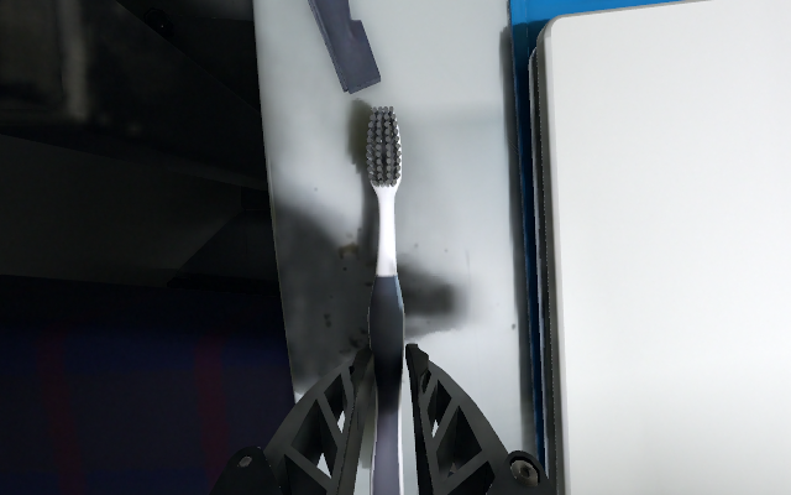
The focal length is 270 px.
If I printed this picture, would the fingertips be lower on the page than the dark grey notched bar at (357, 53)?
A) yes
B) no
A

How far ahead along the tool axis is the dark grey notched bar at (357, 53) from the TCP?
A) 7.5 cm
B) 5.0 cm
B

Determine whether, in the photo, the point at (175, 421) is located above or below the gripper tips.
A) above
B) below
B

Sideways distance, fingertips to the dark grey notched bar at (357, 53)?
Left 1.5 cm.

